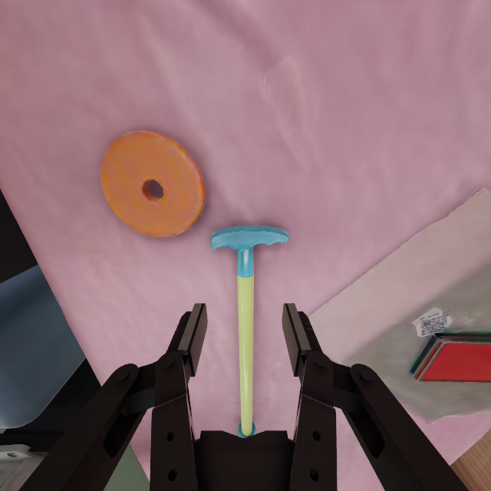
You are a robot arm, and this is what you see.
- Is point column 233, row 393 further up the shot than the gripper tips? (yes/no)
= no
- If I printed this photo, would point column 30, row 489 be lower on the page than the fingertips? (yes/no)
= yes
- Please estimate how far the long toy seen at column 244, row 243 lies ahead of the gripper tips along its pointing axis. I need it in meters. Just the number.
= 0.065
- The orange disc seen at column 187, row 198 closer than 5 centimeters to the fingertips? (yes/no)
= no
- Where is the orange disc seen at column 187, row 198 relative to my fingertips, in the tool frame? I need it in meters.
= left: 0.050, up: 0.069, forward: 0.069
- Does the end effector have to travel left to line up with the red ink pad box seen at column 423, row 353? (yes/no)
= no
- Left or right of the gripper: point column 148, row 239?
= left
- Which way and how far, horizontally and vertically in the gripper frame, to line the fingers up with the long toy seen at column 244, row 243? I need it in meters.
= left: 0.001, up: 0.027
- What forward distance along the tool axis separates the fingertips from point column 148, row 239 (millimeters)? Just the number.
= 83
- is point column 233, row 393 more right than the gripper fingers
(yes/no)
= no
